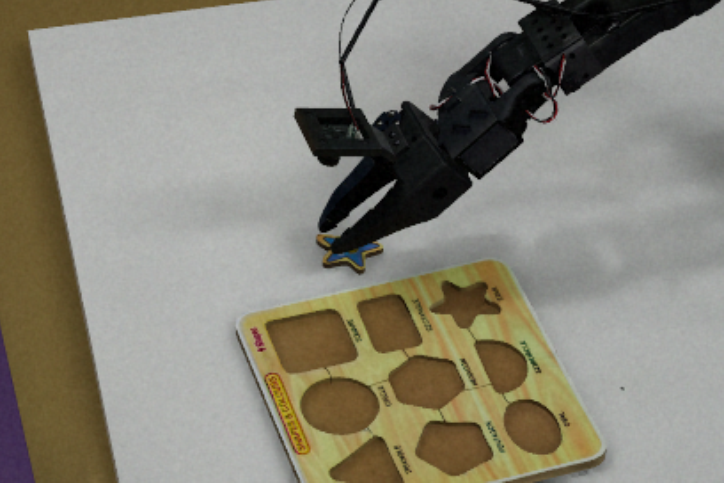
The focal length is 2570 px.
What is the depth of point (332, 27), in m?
1.874
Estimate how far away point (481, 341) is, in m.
1.621
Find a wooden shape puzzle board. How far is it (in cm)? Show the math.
Location: (391, 414)
Opposite edges: (273, 423), (559, 358)
Size in the image = √((559 - 273)² + (423 - 358)²) = 293 px
Actual size ≈ 18.6 cm
Distance from the camera = focal length × actual size / size in the image = 2570 × 18.6 / 293 = 163.1 cm
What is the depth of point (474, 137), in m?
1.574
